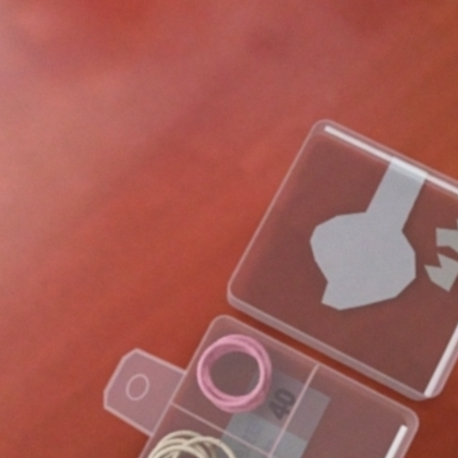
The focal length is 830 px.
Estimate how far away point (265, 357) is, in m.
0.249
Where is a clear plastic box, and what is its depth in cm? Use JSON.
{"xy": [374, 272], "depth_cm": 25.7}
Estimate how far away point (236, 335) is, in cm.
25.0
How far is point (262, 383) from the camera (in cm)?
24.6
